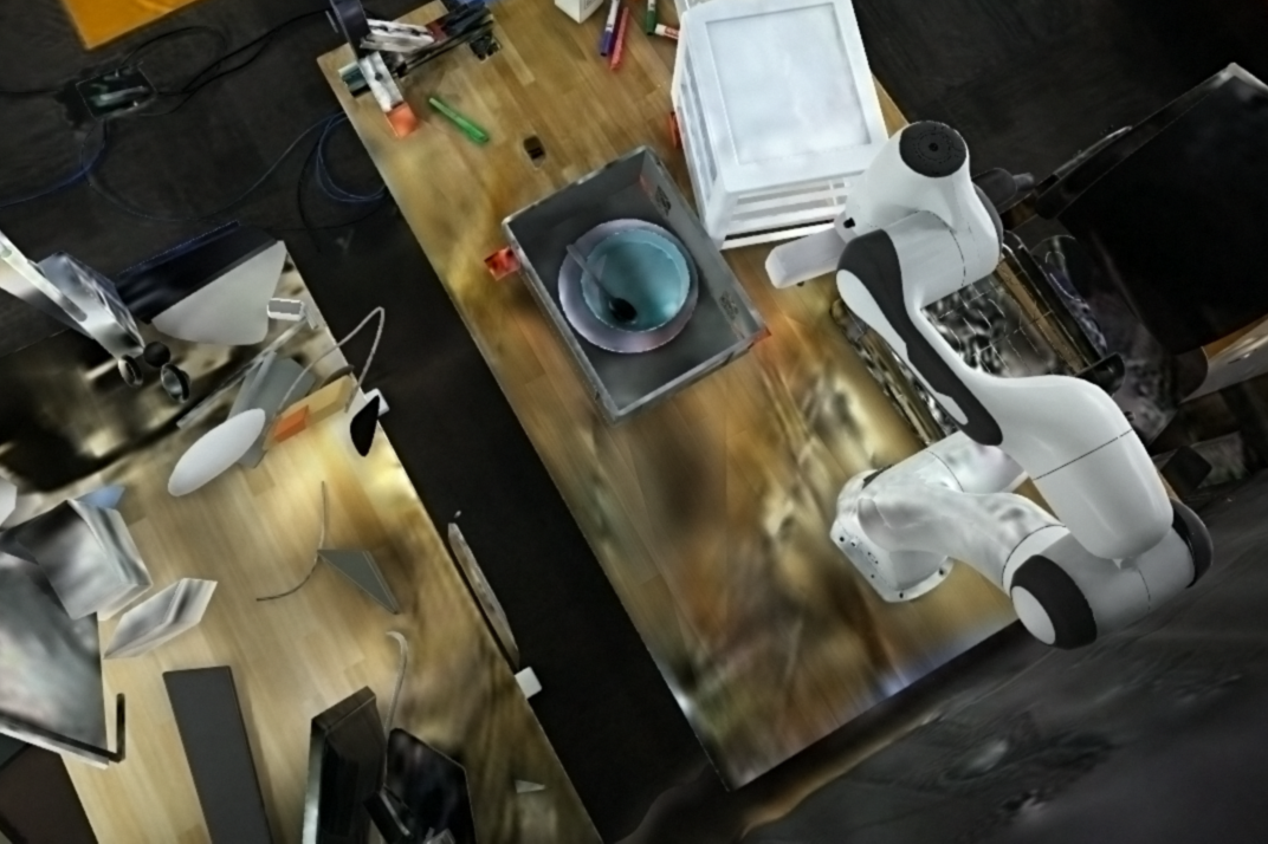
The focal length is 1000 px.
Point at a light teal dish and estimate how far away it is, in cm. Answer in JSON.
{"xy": [639, 277], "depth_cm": 179.5}
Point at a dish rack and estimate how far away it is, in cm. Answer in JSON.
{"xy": [1029, 266], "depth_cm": 173.3}
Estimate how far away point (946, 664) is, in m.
1.921
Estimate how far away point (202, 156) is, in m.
2.644
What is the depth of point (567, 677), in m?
2.358
